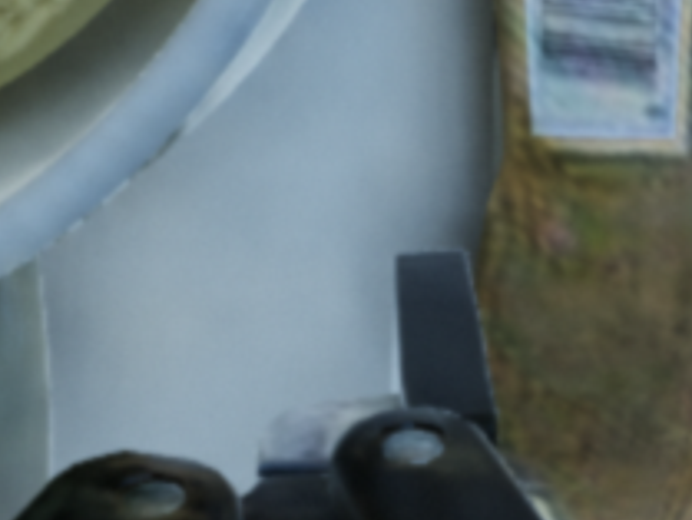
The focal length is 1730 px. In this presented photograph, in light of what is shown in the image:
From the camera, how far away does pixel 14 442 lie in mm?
175

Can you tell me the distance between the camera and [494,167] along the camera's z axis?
204 mm

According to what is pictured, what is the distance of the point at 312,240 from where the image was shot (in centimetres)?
20.8

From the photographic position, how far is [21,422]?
17.6 centimetres

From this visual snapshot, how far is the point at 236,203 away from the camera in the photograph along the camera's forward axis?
0.207 m

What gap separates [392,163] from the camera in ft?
0.673

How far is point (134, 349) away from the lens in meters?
0.212

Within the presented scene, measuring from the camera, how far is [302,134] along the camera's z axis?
205mm
